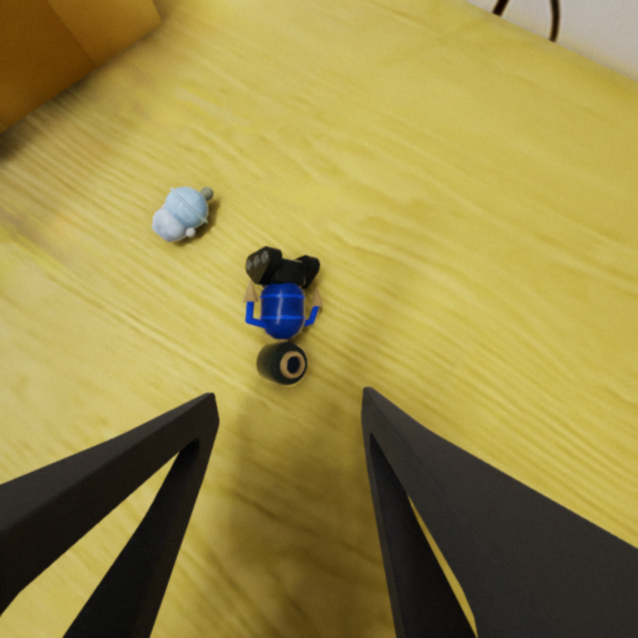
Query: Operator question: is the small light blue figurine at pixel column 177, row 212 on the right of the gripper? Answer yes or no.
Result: no
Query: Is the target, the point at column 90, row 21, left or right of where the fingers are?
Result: left
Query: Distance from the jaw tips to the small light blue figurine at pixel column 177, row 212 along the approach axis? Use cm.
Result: 6.8cm
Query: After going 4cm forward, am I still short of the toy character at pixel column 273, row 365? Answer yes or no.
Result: no
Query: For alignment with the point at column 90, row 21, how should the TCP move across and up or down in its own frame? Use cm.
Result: left 12.4cm; up 16.9cm
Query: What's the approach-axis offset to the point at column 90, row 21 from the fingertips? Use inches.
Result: 5.2in
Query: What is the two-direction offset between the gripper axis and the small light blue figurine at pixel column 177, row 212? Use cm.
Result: left 6.1cm; up 6.4cm
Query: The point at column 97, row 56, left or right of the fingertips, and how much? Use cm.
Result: left 13.0cm
